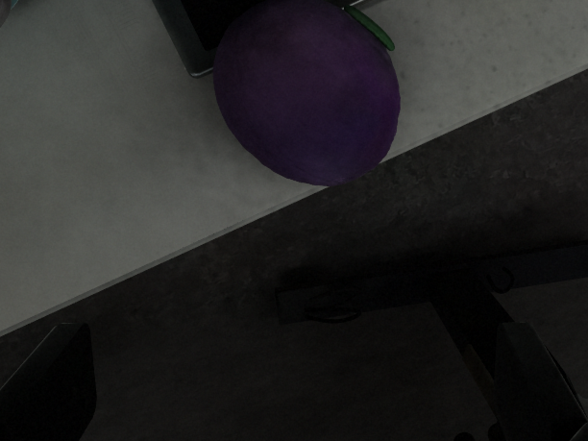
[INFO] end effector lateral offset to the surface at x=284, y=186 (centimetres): left by 1.5
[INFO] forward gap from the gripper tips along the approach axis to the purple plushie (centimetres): 9.8
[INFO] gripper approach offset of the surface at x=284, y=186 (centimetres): 15.8
